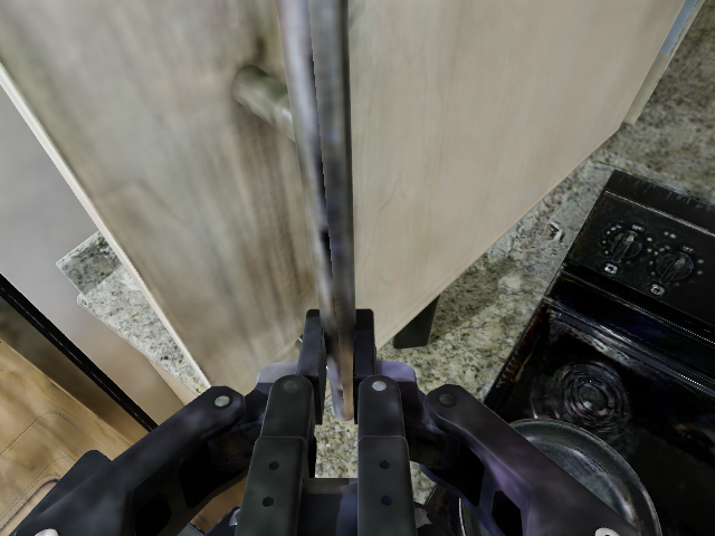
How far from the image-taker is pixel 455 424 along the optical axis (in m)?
0.126

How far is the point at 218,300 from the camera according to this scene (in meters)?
0.156

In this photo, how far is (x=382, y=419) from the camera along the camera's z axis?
127mm

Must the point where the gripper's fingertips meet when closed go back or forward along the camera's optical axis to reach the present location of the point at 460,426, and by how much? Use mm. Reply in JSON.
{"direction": "back", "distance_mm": 58}

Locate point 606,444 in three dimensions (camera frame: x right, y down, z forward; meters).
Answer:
(0.378, 0.269, 0.741)

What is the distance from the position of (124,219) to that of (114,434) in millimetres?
1967

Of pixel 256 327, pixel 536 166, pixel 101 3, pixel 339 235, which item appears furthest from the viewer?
pixel 536 166

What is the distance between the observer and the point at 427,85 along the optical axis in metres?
0.169

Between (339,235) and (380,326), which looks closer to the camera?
(339,235)

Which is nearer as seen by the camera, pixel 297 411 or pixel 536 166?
pixel 297 411

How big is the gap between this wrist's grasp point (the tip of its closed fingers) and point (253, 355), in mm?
38

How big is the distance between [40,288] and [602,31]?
3.418ft

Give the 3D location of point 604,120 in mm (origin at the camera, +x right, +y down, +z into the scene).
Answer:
(193, -115, 379)

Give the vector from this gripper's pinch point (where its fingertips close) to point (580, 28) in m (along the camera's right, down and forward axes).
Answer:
(0.115, -0.141, 0.054)

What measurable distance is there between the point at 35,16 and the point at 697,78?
0.766 m

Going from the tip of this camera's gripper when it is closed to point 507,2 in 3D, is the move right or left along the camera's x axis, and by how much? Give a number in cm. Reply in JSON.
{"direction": "right", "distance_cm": 6.1}

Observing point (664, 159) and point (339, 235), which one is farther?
point (664, 159)

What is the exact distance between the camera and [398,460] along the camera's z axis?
0.111 m

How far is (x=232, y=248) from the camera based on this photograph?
14.6 centimetres

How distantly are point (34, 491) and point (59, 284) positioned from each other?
1.119 metres

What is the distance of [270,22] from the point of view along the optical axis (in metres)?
0.109

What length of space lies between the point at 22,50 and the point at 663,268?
83.7cm

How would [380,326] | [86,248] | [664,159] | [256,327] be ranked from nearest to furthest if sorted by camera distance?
[256,327] → [380,326] → [664,159] → [86,248]

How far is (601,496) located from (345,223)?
2.631ft

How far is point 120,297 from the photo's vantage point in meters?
1.034

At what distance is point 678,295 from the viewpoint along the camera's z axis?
29.70 inches

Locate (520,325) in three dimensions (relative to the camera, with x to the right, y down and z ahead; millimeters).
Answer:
(329, 116, 985)
